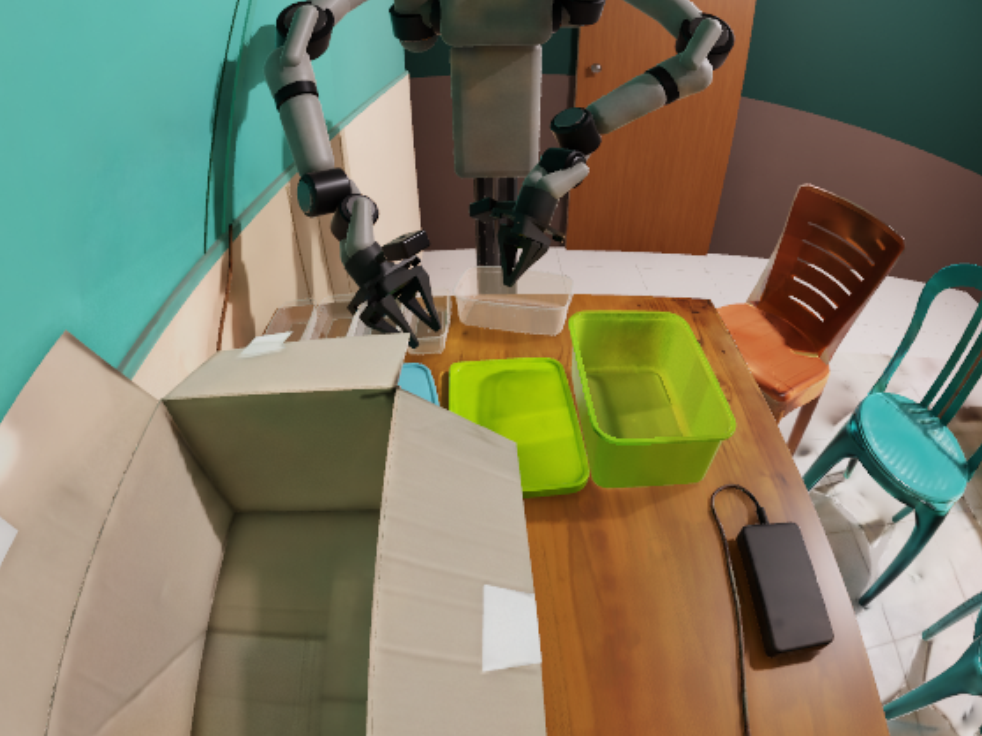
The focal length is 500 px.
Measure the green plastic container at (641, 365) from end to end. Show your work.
Real span ≈ 17.8 cm
Edges: (576, 401), (723, 391)
Apparent span = √((723 − 576)² + (401 − 391)²) = 147 px
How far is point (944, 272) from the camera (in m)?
0.951
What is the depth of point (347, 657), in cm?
42.7
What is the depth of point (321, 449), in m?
0.464
